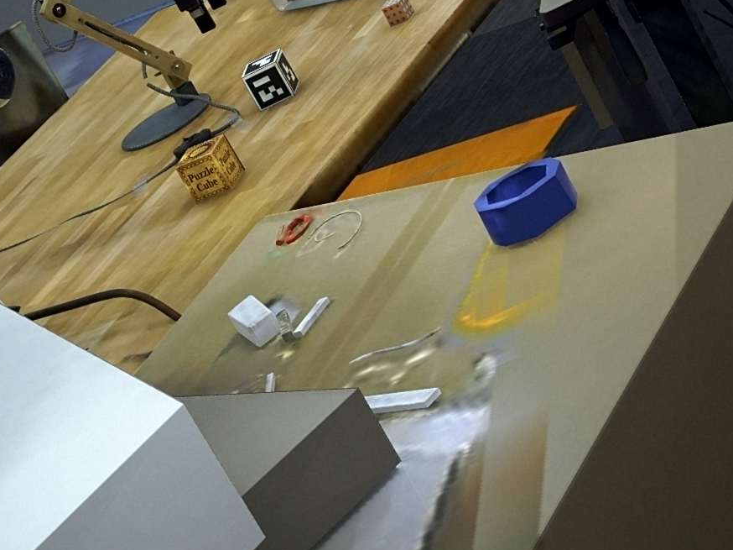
Which is closer to the camera if you compare the puzzle box near (210,169) and the point at (533,402)? Tell me briefly.
That's the point at (533,402).
Which is closer to the camera if you compare the point at (75,342) and the point at (522,320)? Tell me briefly.
That's the point at (522,320).
Which is closer to the camera if you compare the point at (340,353) and the point at (451,18)? Tell me briefly.
That's the point at (340,353).
Camera distance of the point at (345,520)? Report lengths in metres. Tell me briefly.
It's 2.69 m away.
At what distance from the camera does the point at (707,337) appear? Report lengths in metres. Tell me briefly.
The depth is 2.79 m.
